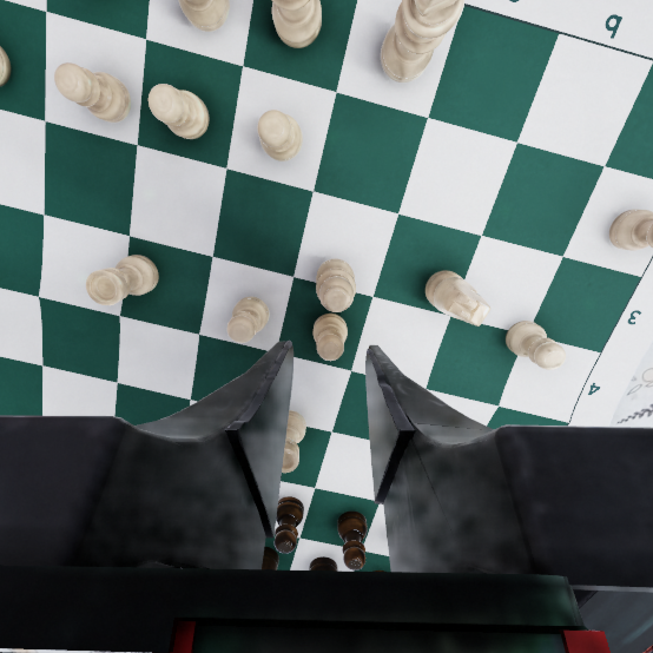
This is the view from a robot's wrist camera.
The white pawn at column 283, row 142 has a depth from the camera of 14 cm.
Between the white pawn at column 283, row 142 and the spot at column 345, row 357, the distance is 10 cm.
The spot at column 345, row 357 has a depth from the camera of 19 cm.
The spot at column 216, row 305 has a depth from the camera of 18 cm.
The spot at column 231, row 367 sits 19 cm from the camera.
